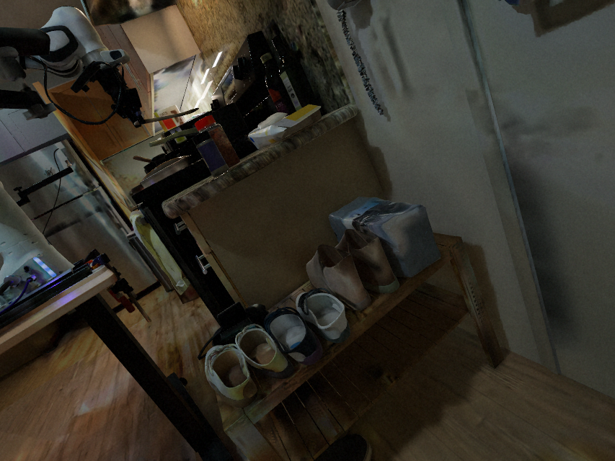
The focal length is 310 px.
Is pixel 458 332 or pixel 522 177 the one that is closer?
pixel 522 177

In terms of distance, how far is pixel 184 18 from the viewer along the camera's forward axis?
1.57 metres

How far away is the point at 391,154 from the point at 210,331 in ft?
5.03

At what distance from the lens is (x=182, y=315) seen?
2258mm

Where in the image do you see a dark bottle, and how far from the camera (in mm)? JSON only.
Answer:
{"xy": [293, 67], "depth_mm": 940}

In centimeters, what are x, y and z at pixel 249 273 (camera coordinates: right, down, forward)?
(-16.9, 12.3, 86.7)

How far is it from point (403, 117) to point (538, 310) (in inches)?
22.82

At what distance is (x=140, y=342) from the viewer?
7.111 feet

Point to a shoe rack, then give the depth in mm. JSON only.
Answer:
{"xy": [432, 314], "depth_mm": 924}

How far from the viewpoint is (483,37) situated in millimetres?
552

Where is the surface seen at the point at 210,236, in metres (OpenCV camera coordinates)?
(-0.264, 0.016, 0.803)

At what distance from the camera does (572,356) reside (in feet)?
2.57

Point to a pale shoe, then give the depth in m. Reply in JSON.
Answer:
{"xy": [269, 366], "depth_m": 0.594}

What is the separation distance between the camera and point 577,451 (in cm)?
70.6

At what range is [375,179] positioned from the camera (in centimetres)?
102.3

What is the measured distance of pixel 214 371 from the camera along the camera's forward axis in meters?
0.65

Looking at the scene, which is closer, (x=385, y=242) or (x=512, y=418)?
(x=385, y=242)

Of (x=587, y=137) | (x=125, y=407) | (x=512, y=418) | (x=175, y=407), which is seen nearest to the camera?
(x=587, y=137)

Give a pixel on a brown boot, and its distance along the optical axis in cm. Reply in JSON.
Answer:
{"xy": [322, 270], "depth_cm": 73.6}

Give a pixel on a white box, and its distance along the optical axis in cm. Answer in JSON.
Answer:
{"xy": [305, 115], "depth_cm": 78.4}

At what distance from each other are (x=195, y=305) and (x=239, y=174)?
186.9 centimetres

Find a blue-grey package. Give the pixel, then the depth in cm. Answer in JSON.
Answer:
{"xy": [412, 243], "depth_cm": 71.3}

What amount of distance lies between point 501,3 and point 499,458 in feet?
3.08
